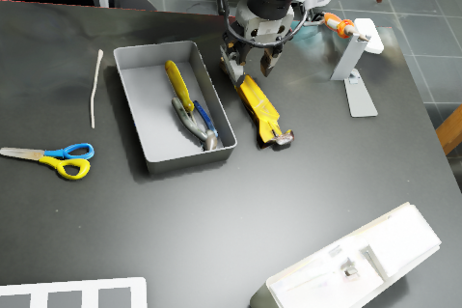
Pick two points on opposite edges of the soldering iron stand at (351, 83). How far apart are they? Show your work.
True span ≈ 11.5 cm
Endpoints: (347, 45), (356, 117)
Span in pixels = sqrt((356 - 347)^2 + (117 - 45)^2) = 73 px
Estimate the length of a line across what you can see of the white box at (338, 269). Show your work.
True span ≈ 7.7 cm
Endpoints: (323, 248), (364, 304)
Span in pixels = sqrt((364 - 323)^2 + (304 - 248)^2) = 69 px
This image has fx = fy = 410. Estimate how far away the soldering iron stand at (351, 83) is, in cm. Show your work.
Depth = focal length * true span / span in pixels = 410 * 11.5 / 73 = 64.6 cm
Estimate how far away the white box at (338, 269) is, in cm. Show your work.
Depth = focal length * true span / span in pixels = 410 * 7.7 / 69 = 45.8 cm
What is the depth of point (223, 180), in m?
0.592
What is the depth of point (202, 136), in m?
0.594
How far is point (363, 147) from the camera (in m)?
0.666
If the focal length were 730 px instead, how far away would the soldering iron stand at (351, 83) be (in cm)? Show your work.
Depth = focal length * true span / span in pixels = 730 * 11.5 / 73 = 115.0 cm
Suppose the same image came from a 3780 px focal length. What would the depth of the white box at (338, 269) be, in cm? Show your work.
Depth = focal length * true span / span in pixels = 3780 * 7.7 / 69 = 421.8 cm
